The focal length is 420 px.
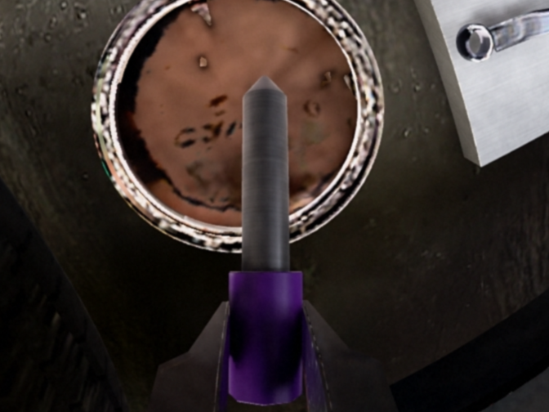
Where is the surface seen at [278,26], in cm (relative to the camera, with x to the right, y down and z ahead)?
(0.2, -6.0, 13.4)

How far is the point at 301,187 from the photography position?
0.527 feet

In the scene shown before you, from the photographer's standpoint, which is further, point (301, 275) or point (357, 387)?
point (301, 275)

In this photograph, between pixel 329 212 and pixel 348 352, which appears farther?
pixel 329 212

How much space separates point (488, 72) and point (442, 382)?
0.17 metres

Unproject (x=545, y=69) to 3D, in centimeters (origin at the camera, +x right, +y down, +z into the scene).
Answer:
(15.9, -7.5, 20.2)

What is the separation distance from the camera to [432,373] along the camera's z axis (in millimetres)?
221

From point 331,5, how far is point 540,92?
161 millimetres

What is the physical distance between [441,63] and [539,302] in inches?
5.96

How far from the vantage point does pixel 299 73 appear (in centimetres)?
14.2

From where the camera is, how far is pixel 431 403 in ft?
0.67

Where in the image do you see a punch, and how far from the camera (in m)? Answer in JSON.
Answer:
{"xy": [265, 284], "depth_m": 0.096}

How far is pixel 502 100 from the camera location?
0.679 feet

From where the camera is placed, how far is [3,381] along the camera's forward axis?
13.5 cm

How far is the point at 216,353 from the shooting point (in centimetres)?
8.0

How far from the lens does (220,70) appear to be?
140 mm

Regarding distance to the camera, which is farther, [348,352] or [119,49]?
[119,49]

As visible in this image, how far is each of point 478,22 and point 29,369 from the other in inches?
10.78
